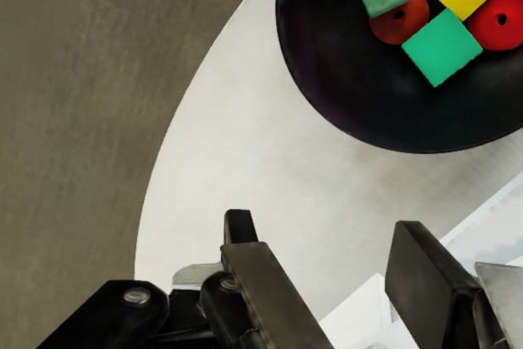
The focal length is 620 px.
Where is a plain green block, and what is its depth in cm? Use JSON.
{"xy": [453, 48], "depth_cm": 36.4}
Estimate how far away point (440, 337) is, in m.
0.134
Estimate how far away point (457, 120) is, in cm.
37.3
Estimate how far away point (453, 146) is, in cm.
35.6
